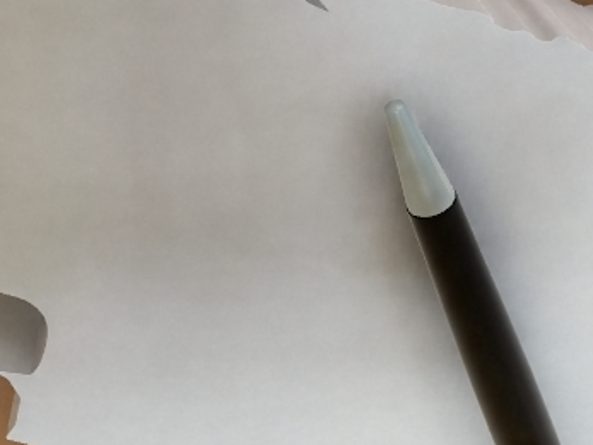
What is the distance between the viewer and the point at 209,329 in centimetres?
15.1

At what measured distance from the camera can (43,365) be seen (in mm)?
151

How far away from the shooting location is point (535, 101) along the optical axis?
0.422 ft

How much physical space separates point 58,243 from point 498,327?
77 millimetres

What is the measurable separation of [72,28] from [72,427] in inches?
3.49

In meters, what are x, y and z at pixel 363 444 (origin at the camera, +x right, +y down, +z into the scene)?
(0.014, 0.048, 0.177)

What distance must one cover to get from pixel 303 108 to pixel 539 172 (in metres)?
0.04

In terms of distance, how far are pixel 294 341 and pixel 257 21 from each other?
66 mm

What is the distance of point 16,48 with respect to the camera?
11.2 cm

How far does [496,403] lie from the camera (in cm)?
15.6

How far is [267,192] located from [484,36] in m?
0.04

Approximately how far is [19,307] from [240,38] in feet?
0.28

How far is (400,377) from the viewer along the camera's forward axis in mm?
165

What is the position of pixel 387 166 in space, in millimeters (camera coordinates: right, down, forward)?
(14, -9, 133)

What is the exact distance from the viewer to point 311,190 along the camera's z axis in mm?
134

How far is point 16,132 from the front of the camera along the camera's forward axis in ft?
0.39

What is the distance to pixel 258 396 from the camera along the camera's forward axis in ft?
0.54

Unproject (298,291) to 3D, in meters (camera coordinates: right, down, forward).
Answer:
(0.000, 0.013, 0.147)
